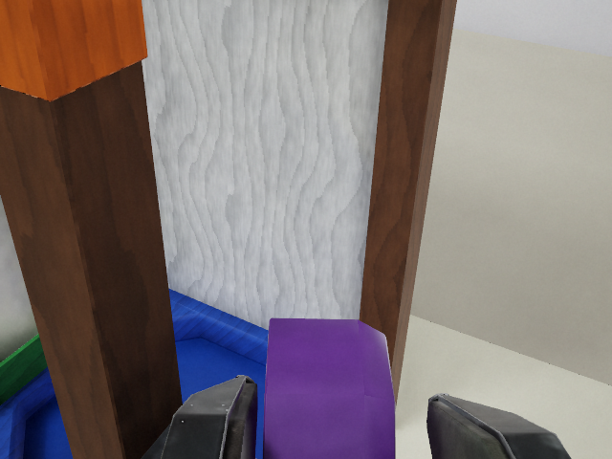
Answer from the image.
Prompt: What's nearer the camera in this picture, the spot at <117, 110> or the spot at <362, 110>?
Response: the spot at <117, 110>

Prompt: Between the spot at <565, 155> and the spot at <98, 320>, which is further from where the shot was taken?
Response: the spot at <565, 155>

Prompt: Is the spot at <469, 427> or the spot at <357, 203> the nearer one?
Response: the spot at <469, 427>

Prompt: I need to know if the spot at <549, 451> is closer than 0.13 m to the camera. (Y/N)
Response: Y

